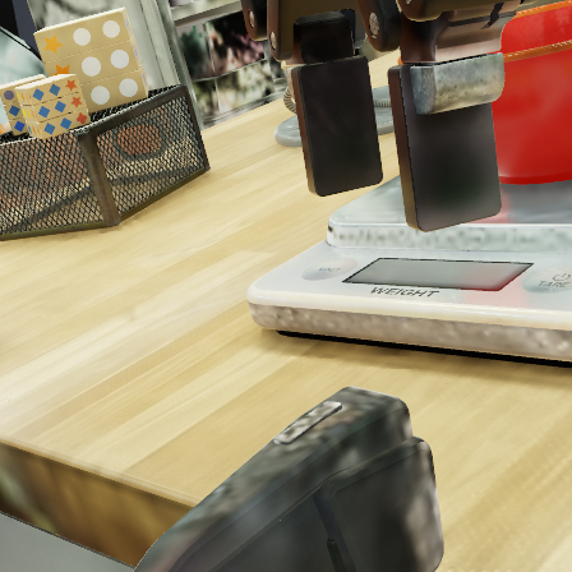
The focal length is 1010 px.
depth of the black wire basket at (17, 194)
61.5 cm
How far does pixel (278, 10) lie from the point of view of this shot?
27.6 cm
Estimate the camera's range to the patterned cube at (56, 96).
57.3 cm
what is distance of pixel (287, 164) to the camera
64.1 cm
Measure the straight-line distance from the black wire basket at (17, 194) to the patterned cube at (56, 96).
7.4 cm
